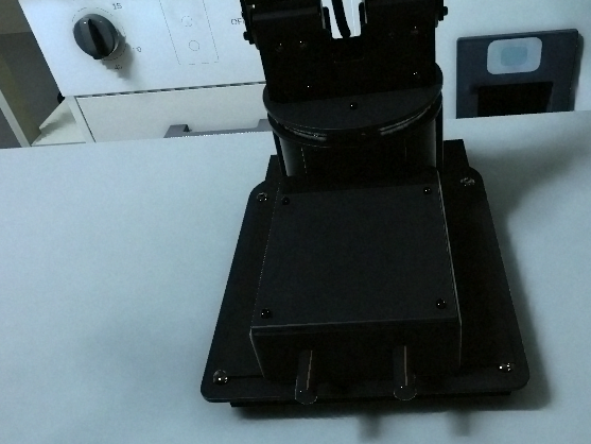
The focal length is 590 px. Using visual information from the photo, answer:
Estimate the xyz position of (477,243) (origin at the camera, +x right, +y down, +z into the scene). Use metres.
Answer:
(0.100, 0.012, 0.317)

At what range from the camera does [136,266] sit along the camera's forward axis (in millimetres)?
392

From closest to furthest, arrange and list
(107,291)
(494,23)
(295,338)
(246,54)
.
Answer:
1. (295,338)
2. (107,291)
3. (494,23)
4. (246,54)

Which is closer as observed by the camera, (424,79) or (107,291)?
(424,79)

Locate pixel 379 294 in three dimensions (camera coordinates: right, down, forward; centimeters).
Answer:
(3.6, 3.1, 25.0)

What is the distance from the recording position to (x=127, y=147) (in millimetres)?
523

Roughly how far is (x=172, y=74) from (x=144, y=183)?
190 millimetres

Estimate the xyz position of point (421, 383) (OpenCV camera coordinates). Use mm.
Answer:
(56, 72, 255)

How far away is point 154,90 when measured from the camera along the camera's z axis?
25.19 inches

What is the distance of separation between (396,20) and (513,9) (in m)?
0.290

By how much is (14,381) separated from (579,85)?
533mm

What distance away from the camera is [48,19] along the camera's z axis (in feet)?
1.981

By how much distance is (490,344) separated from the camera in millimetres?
262

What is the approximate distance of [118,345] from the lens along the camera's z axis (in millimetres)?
338

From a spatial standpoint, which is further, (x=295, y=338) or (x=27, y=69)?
(x=27, y=69)

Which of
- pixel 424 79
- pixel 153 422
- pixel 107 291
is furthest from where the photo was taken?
pixel 107 291

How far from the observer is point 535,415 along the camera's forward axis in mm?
256

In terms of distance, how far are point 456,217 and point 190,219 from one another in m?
0.187

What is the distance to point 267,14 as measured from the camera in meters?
0.301

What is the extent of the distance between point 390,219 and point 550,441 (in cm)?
12.4

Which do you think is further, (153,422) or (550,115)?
(550,115)

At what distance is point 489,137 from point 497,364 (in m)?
0.236

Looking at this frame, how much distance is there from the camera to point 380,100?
31.2cm
